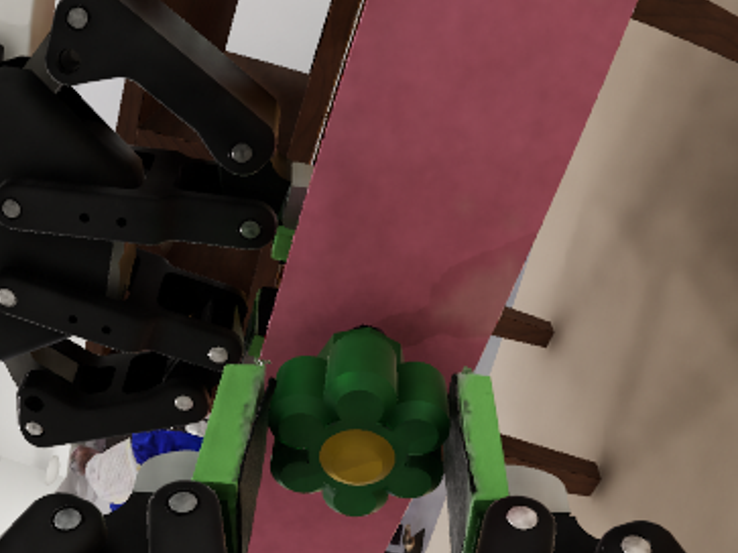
Q1. i need the depth for the spot at pixel x=427, y=482
(Unit: m) Round it.
A1. 0.15

Q2. How far apart are the spot at pixel x=314, y=456 and the spot at pixel x=385, y=247 in real space, point to point, in m? Round it.
A2. 0.05

Q3. Could you estimate how far the green knob at x=362, y=407 is from the camera, in m? Round it.
A3. 0.14

Q4. Is the spot at pixel x=147, y=257 or is the spot at pixel x=314, y=456 the farther one from the camera?
A4. spot at pixel x=147, y=257

Q5. Determine whether the spot at pixel x=576, y=261 or the spot at pixel x=377, y=177 is closer to the camera.
A5. spot at pixel x=377, y=177

Q6. Camera-to-spot at pixel x=385, y=247 range, in m? Round it.
A6. 0.17

